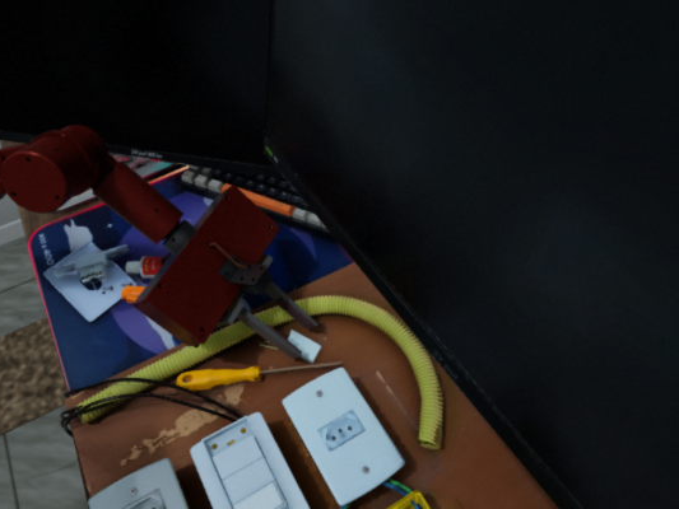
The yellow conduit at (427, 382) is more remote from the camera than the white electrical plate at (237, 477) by 4.2 in.
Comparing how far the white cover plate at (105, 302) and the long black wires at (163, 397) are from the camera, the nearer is the long black wires.
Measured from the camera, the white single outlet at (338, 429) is 19.9 in away.
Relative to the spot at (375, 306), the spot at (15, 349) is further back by 30.3 in.
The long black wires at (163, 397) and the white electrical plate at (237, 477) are 4.4 in apart.
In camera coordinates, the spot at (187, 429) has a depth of 21.3 in.
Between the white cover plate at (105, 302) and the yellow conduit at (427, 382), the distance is 16.8 in.
